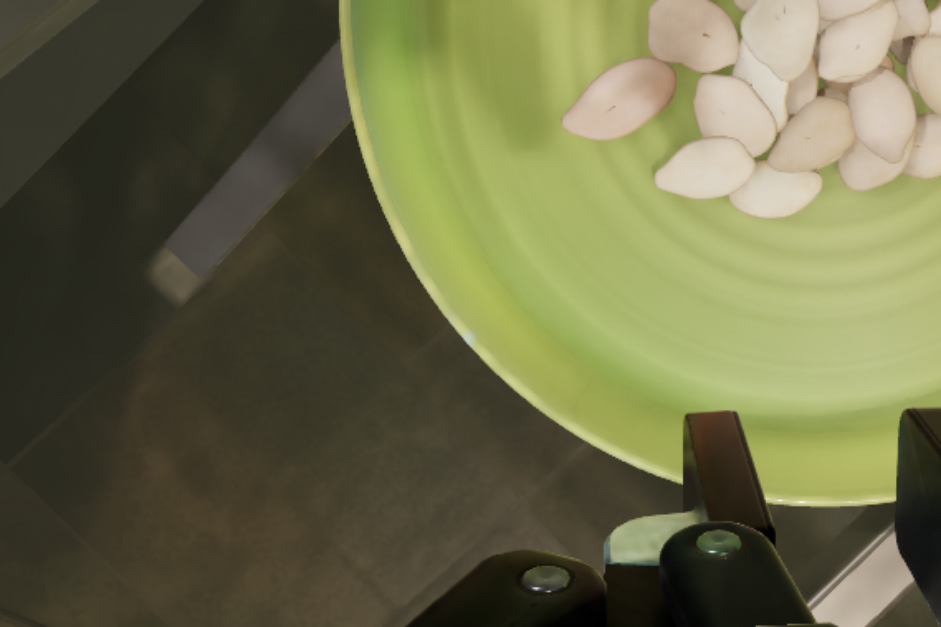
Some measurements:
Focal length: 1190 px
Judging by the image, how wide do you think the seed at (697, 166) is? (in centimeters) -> 1.2 centimeters
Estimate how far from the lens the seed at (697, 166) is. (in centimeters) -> 23.3 centimeters
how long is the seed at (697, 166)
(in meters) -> 0.020 meters
